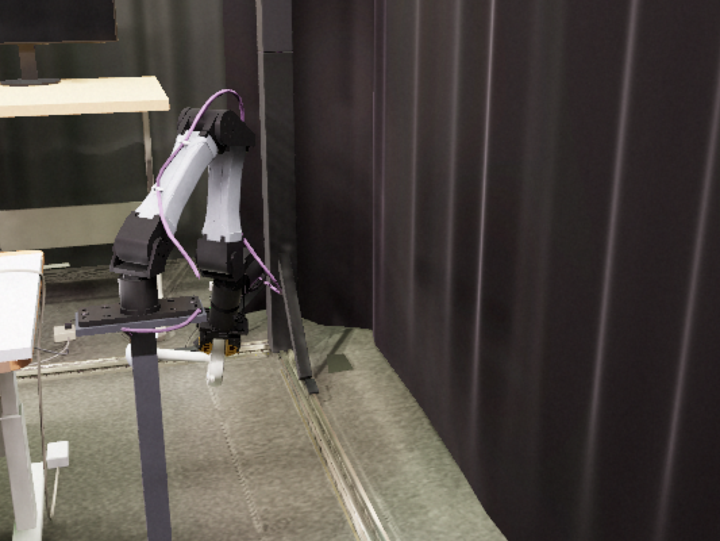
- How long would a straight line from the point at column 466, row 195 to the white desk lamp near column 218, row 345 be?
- 0.63 meters.
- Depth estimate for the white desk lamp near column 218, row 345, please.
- 1.71 meters.
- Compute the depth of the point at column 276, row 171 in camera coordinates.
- 2.43 meters.
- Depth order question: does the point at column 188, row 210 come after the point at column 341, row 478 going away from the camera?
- Yes.
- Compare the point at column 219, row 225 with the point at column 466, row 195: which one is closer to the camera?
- The point at column 219, row 225.
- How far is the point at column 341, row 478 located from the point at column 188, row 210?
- 1.92 meters.
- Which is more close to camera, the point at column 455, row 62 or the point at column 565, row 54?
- The point at column 565, row 54.
